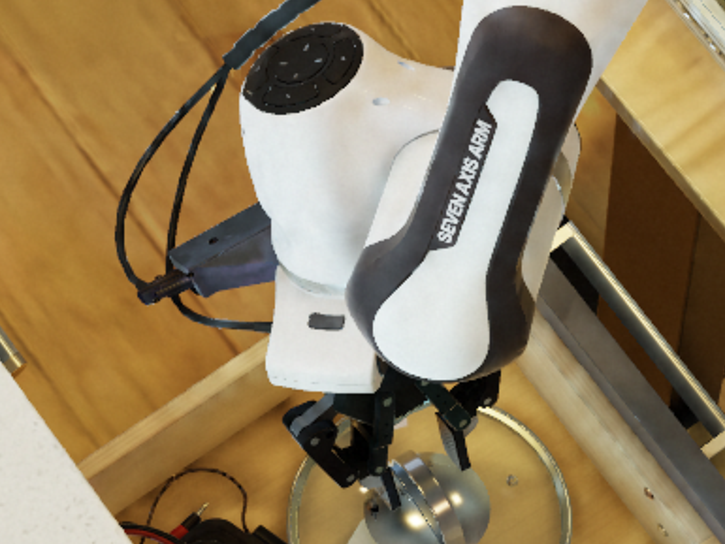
Question: Estimate the real-world distance between pixel (366, 102) and pixel (128, 144). Give it in cm.
Answer: They're about 125 cm apart.

Question: Find the depth of pixel (573, 305). Give it in cm.
Answer: The camera is 239 cm from pixel (573, 305).

Question: I'm trying to figure out if pixel (38, 418) or pixel (48, 381) is closer to the camera. Which?
Answer: It's pixel (38, 418).

Question: How far back from the lens is pixel (128, 144)? Give it in cm.
Answer: Depth: 338 cm.

